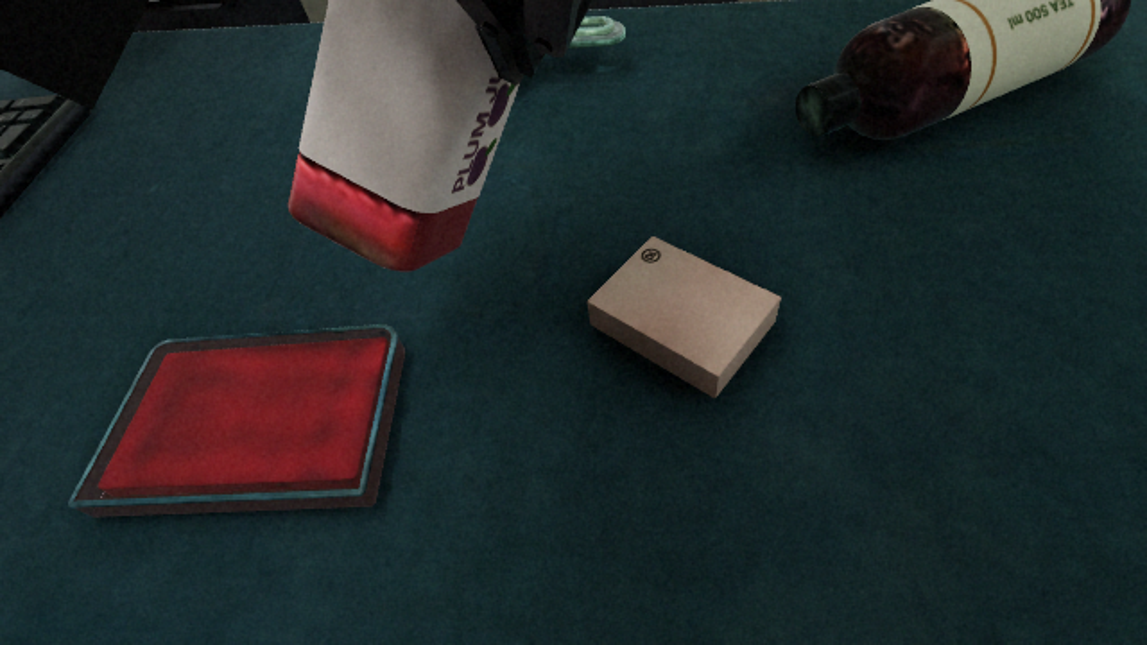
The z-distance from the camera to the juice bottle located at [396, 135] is 0.200 m.
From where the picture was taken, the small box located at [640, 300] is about 0.280 m away.
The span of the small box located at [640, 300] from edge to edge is 0.073 m.
